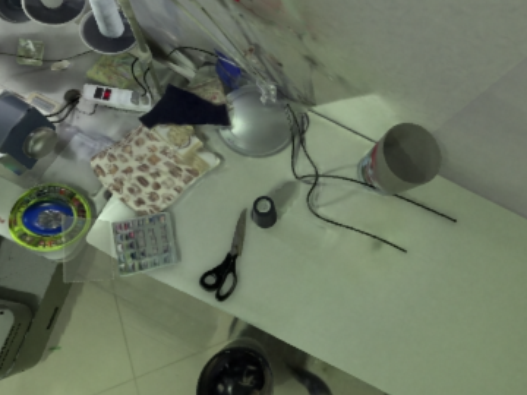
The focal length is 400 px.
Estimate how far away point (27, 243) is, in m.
0.859
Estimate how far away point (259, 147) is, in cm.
97.4
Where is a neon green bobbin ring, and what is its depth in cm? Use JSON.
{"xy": [43, 245], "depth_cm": 86.2}
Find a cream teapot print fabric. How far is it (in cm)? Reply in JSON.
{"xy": [129, 171], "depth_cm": 89.3}
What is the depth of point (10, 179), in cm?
91.0
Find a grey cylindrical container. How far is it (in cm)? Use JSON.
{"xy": [410, 147], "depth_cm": 98.0}
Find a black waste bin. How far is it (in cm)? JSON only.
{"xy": [248, 373], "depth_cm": 130.2}
